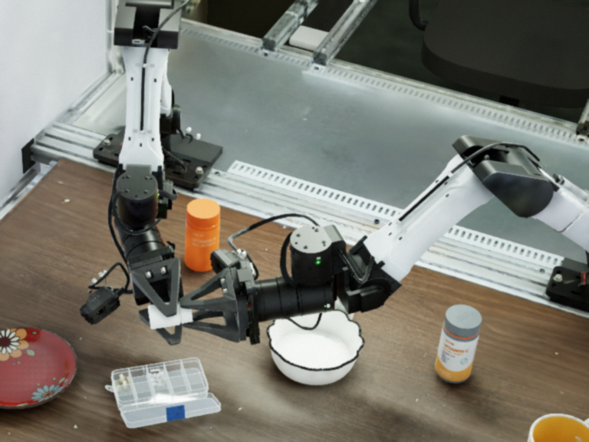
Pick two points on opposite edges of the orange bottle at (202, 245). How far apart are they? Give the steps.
True size ≈ 5.2 cm
Opposite edges: (185, 245), (218, 245)
Size in the image = 218 - 185 = 33 px
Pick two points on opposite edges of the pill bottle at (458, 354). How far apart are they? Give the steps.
True size ≈ 5.2 cm
Opposite edges: (437, 350), (473, 357)
Size in the image = √((473 - 437)² + (357 - 350)²) = 37 px
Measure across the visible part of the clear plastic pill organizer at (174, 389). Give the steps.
True size ≈ 13.3 cm
Opposite edges: (116, 400), (207, 383)
Size in the image = √((207 - 116)² + (400 - 383)²) = 93 px
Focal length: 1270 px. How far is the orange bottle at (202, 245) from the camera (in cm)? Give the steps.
Distance from the camera = focal length × true size / size in the image = 1270 × 5.2 / 33 = 200.1 cm
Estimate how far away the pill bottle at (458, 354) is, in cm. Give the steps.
Distance from the camera = focal length × true size / size in the image = 1270 × 5.2 / 37 = 178.5 cm
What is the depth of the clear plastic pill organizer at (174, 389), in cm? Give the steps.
Distance from the camera = focal length × true size / size in the image = 1270 × 13.3 / 93 = 181.6 cm
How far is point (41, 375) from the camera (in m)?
1.772
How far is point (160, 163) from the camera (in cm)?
184.1
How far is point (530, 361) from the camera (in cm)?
188.3
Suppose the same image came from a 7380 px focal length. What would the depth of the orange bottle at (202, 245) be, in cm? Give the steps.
Distance from the camera = focal length × true size / size in the image = 7380 × 5.2 / 33 = 1162.9 cm
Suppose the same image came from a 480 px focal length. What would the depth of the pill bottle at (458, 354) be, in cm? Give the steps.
Distance from the camera = focal length × true size / size in the image = 480 × 5.2 / 37 = 67.5 cm
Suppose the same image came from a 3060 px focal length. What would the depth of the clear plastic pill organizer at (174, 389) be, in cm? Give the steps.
Distance from the camera = focal length × true size / size in the image = 3060 × 13.3 / 93 = 437.6 cm
